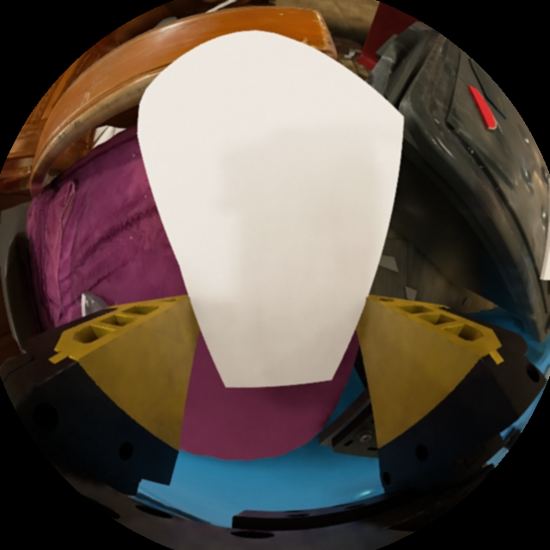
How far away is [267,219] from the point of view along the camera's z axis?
0.231 ft

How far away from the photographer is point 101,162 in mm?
149

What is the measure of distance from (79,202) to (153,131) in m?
0.216

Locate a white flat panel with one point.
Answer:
[259, 149]

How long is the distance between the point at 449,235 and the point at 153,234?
503mm

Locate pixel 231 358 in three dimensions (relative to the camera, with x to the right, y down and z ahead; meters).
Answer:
(-0.019, 0.037, 0.082)

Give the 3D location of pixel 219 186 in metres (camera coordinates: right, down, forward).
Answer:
(-0.021, -0.033, 0.068)

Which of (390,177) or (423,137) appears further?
(423,137)

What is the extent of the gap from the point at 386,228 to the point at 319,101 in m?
0.060

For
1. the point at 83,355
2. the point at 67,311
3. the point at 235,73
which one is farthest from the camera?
the point at 67,311

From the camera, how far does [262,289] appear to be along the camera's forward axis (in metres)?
0.075

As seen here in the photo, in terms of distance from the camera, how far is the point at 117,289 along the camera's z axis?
0.163m

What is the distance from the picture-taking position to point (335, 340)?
8.0 centimetres

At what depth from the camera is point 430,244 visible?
0.439 m

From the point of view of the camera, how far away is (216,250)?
0.238ft

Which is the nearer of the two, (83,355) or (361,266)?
(83,355)

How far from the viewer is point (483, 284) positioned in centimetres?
33.0

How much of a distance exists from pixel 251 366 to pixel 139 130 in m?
0.121
